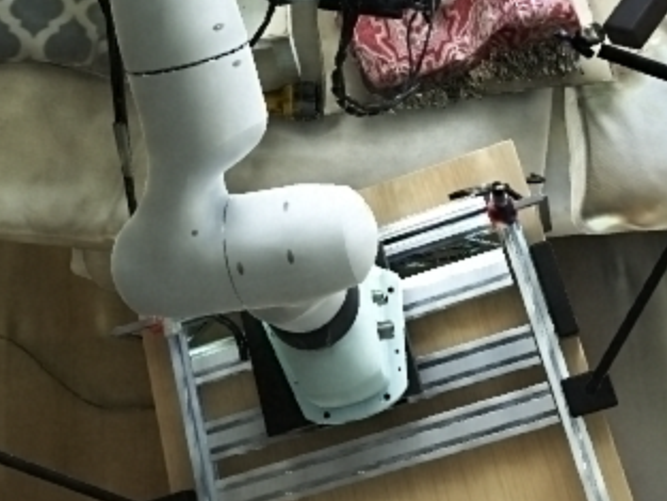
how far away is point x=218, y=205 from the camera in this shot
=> Approx. 85.5 cm
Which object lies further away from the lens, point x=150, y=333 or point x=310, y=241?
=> Point x=150, y=333
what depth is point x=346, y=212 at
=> Approx. 82.7 cm
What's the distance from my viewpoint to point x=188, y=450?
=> Approx. 126.9 cm
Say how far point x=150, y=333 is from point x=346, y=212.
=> Approx. 57.8 cm
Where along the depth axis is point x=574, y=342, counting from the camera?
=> Approx. 116.8 cm
